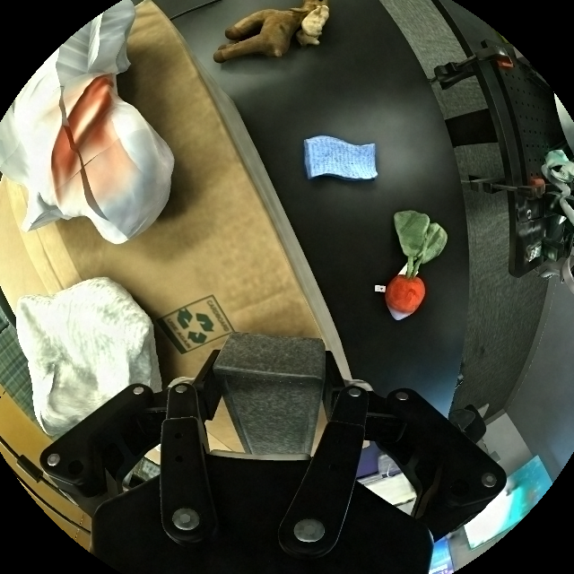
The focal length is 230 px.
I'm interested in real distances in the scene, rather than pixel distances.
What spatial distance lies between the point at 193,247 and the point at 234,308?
4.2cm

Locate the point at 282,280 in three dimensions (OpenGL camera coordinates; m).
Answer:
(-0.003, 0.004, -0.120)

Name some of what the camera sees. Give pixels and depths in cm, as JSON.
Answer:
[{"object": "brown toy animal", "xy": [278, 32], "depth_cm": 18.6}, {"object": "blue sponge", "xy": [360, 166], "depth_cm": 30.6}, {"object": "grey block", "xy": [284, 383], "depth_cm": 9.9}]

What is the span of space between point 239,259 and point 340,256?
30.0 centimetres

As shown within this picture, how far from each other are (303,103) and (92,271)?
36.2cm

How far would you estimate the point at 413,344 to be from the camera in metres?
0.48

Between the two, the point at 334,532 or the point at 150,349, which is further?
the point at 150,349

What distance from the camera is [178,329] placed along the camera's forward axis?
13.7 cm

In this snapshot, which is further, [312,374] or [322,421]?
[322,421]

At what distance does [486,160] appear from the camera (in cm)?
85.9

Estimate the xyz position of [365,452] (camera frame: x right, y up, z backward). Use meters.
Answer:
(0.323, -0.681, -0.727)

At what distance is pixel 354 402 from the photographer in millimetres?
72

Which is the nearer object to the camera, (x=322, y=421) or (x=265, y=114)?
(x=322, y=421)

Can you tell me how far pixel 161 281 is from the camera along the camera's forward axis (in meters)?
0.12

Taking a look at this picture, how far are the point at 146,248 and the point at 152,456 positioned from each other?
0.35 m

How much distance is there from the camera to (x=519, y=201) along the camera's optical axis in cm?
22.8

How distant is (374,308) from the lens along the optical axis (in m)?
0.43

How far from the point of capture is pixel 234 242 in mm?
112
